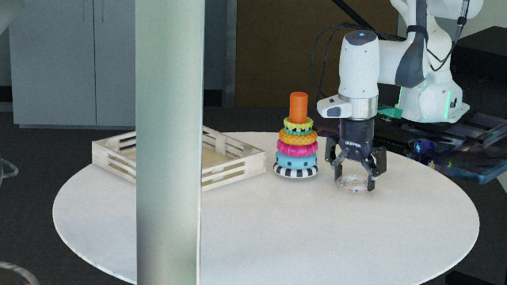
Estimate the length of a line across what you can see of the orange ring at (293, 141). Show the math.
True size ~ 8.7 cm
Opposite edges: (279, 136), (316, 138)
Size in pixels = sqrt((316 - 279)**2 + (138 - 136)**2) = 37 px
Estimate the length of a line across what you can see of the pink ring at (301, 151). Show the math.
True size ~ 9.4 cm
Opposite edges: (276, 147), (317, 149)
Size in pixels = sqrt((317 - 276)**2 + (149 - 147)**2) = 41 px
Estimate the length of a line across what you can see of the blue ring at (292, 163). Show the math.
True size ~ 9.5 cm
Opposite edges: (275, 159), (316, 161)
Size in pixels = sqrt((316 - 275)**2 + (161 - 159)**2) = 41 px
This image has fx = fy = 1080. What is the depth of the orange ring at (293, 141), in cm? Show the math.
Depth = focal length * true size / size in pixels = 1080 * 8.7 / 37 = 253.9 cm
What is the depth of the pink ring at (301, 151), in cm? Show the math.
Depth = focal length * true size / size in pixels = 1080 * 9.4 / 41 = 247.6 cm
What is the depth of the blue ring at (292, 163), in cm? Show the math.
Depth = focal length * true size / size in pixels = 1080 * 9.5 / 41 = 250.2 cm
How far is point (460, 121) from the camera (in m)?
2.95
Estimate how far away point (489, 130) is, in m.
2.88
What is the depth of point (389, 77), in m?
2.37
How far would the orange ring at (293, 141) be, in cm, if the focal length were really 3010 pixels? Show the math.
Depth = focal length * true size / size in pixels = 3010 * 8.7 / 37 = 707.8 cm
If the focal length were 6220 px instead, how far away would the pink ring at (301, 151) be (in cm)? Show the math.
Depth = focal length * true size / size in pixels = 6220 * 9.4 / 41 = 1426.0 cm
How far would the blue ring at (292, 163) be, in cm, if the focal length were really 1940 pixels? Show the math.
Depth = focal length * true size / size in pixels = 1940 * 9.5 / 41 = 449.5 cm
